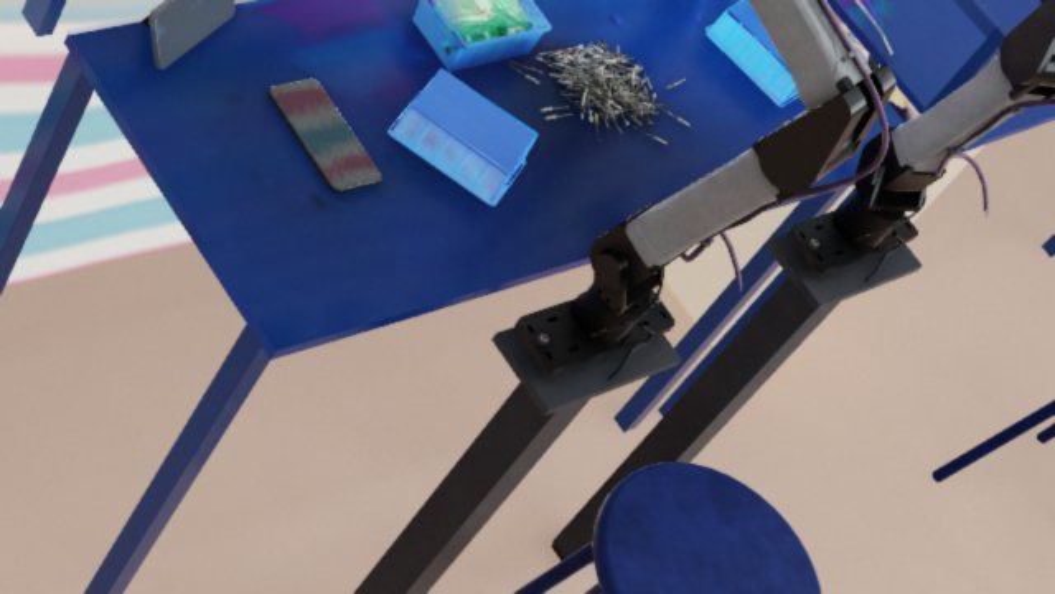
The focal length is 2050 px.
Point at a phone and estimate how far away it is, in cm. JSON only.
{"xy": [318, 109], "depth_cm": 225.9}
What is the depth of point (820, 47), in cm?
188.3
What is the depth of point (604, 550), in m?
2.457
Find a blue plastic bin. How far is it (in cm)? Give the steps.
Pixel: (488, 137)
Endpoints: (440, 171), (488, 100)
Size in the image = √((488 − 440)² + (171 − 100)²) = 86 px
Actual size ≈ 10.2 cm
Depth = focal length × actual size / size in the image = 2050 × 10.2 / 86 = 243.1 cm
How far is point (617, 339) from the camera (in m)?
2.191
